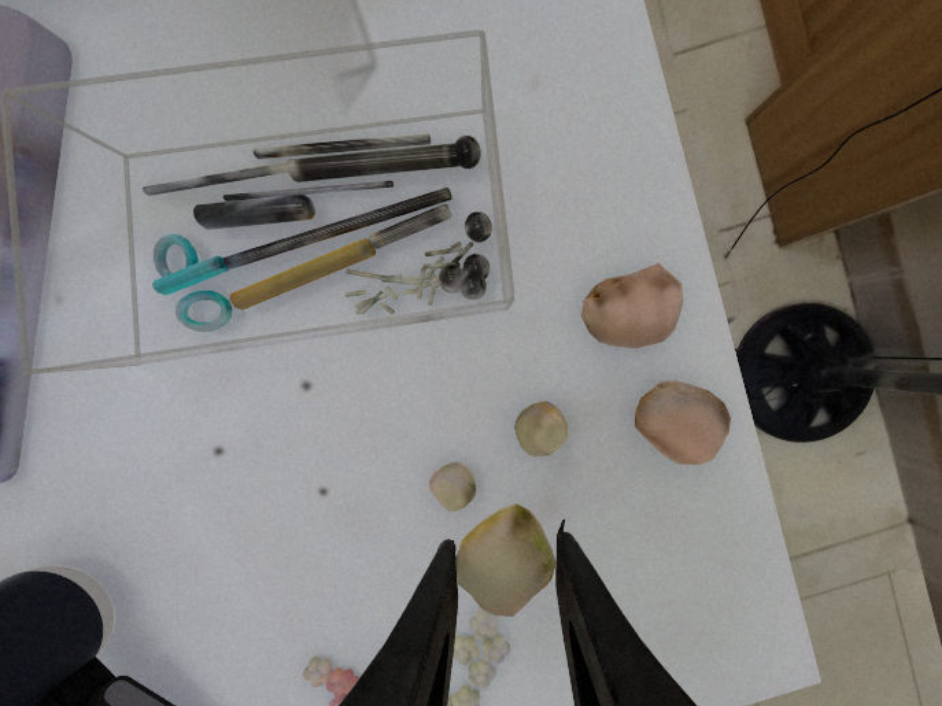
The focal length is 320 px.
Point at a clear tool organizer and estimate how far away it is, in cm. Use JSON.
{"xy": [89, 158], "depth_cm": 12.8}
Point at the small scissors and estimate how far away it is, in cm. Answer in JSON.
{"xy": [226, 263], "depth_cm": 13.4}
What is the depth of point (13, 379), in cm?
14.0
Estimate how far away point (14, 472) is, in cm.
14.7
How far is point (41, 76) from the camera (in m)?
0.13
